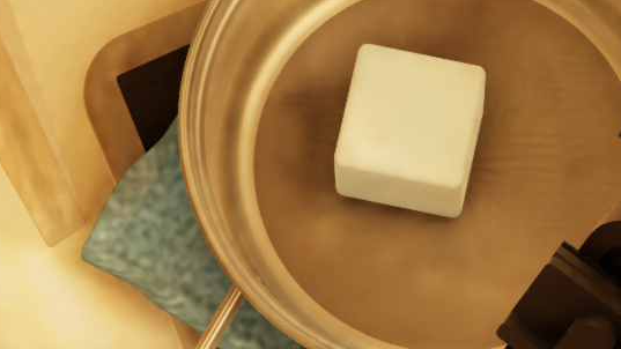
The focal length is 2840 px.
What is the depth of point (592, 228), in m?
0.54
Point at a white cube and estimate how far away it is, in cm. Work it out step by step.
Position in the image: (393, 142)
Edge pixels: (343, 116), (476, 144)
Span in the image = sqrt((476 - 343)**2 + (144 - 116)**2) = 136 px
Real span ~ 2.6 cm
Distance = focal length * real span / span in the image = 2840 * 2.6 / 136 = 54.3 cm
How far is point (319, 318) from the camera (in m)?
0.54
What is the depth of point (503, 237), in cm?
54.2
